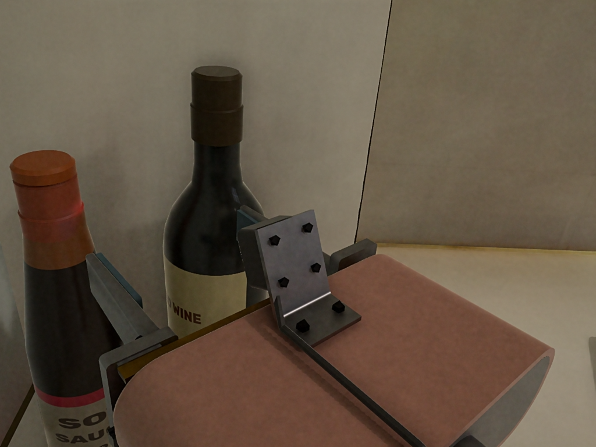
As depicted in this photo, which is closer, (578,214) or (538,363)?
(538,363)

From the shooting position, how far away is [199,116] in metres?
0.290

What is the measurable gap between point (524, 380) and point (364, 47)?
0.231 metres

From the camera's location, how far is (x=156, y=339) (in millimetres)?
181

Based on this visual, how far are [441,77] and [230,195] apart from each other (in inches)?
15.34

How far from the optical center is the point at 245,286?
13.05 inches

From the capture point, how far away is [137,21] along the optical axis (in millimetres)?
316

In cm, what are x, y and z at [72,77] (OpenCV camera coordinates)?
(-14.7, -9.6, 33.0)

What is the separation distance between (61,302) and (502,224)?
59.4 cm

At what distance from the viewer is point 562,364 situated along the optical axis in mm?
537

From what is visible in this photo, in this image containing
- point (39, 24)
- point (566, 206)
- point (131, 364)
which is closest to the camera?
point (131, 364)

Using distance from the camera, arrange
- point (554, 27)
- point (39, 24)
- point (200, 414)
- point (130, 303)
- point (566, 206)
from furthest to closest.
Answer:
point (566, 206), point (554, 27), point (39, 24), point (130, 303), point (200, 414)

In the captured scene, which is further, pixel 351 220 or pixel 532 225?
pixel 532 225

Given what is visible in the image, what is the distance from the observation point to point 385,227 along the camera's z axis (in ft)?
2.306

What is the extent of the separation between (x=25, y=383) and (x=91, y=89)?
272 mm

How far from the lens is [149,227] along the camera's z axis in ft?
1.277

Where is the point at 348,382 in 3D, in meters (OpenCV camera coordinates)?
(0.016, 0.049, 0.157)

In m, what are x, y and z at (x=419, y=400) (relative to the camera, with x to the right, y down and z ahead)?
(0.038, 0.056, 0.159)

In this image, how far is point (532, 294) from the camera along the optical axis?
0.643m

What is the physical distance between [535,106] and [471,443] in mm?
569

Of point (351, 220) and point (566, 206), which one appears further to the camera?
point (566, 206)

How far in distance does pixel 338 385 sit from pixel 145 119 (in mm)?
251

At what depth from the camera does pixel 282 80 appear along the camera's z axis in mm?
339
